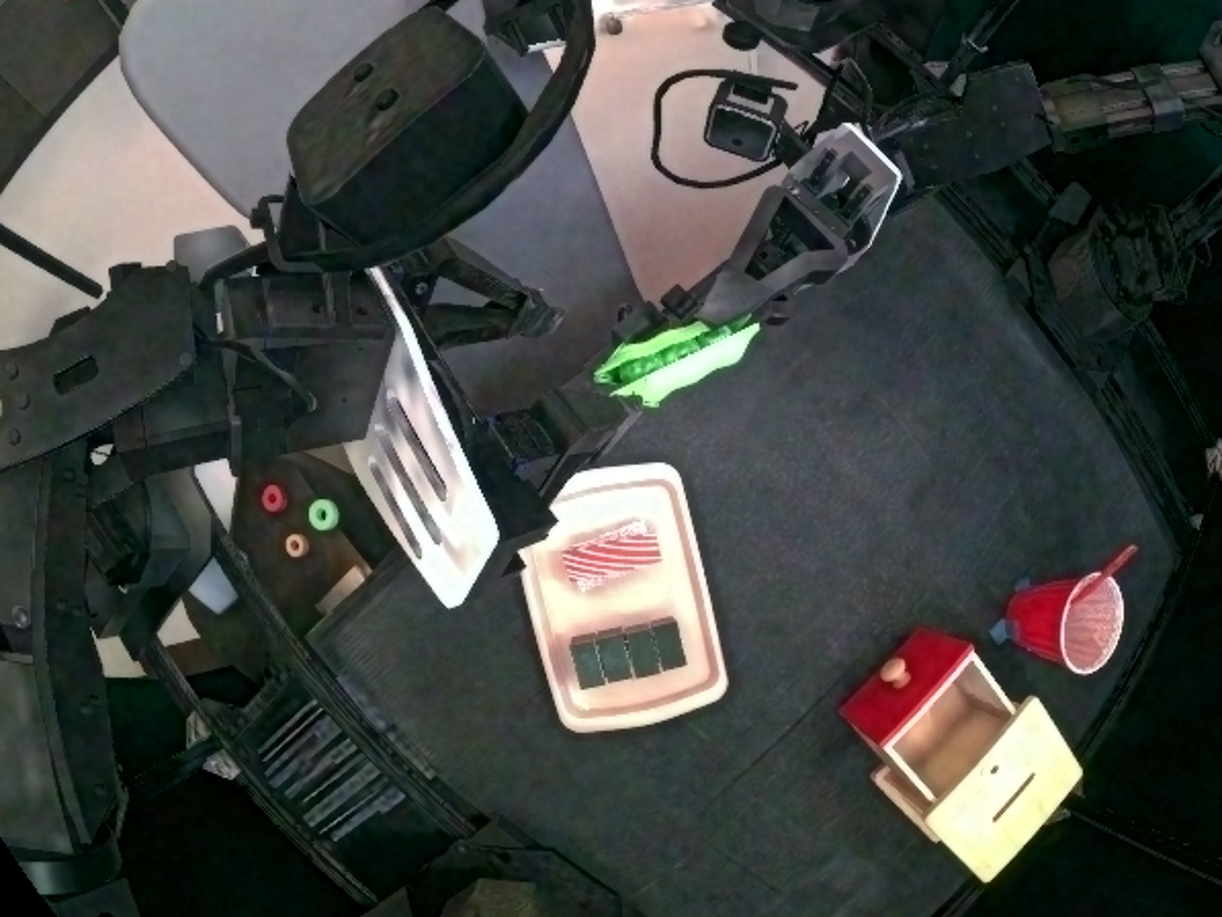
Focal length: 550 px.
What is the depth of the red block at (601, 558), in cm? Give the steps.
Real size ≈ 7.6 cm
Endpoints: (565, 567), (658, 546)
Apparent size = √((658 - 565)² + (567 - 546)²) = 95 px
Depth = focal length · real size / apparent size = 550 · 7.6 / 95 = 44.0 cm
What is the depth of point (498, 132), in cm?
9.4
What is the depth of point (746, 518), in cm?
47.8
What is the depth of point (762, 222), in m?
0.258
